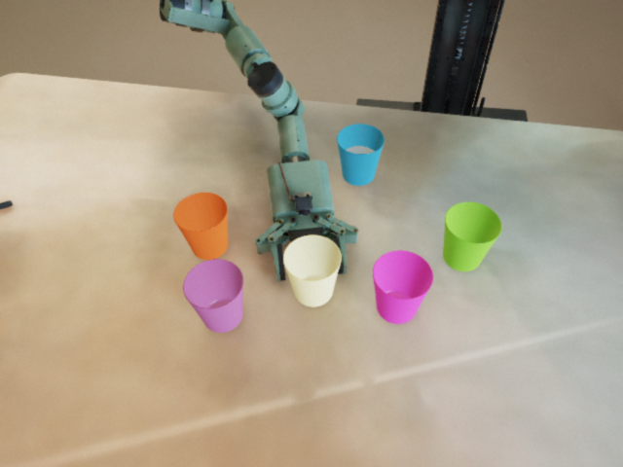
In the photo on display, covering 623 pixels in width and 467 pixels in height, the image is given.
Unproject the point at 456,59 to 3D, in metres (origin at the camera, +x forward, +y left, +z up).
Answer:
(1.318, -0.376, 0.452)

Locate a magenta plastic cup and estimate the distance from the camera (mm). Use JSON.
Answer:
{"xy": [400, 276], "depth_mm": 716}

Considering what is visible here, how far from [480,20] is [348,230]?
2.687 feet

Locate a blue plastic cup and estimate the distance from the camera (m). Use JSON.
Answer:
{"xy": [353, 155], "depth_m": 0.810}

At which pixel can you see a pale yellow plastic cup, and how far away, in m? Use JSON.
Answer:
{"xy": [310, 252], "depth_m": 0.725}

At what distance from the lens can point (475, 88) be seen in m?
1.367

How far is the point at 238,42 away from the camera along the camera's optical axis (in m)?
0.940

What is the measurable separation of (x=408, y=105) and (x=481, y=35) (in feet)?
1.211

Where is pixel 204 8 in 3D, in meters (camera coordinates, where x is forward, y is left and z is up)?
(0.987, 0.208, 0.439)

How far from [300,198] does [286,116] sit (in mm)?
198

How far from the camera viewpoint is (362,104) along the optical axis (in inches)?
64.06

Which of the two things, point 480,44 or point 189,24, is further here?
point 480,44

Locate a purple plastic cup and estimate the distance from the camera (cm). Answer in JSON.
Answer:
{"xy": [218, 305], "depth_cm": 72.9}

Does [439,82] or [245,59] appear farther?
[439,82]

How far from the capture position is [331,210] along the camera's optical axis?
2.542 feet

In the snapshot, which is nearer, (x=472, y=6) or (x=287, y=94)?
(x=287, y=94)

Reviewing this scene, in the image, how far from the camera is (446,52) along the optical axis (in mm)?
1340

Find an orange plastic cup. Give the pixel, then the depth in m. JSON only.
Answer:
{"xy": [201, 229], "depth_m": 0.806}

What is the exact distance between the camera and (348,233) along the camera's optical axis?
2.471 ft

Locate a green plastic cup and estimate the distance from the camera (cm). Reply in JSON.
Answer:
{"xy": [461, 233], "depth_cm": 77.6}

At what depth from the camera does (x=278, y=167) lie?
805 mm

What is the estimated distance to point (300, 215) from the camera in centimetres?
74.9

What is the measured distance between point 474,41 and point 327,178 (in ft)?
2.489
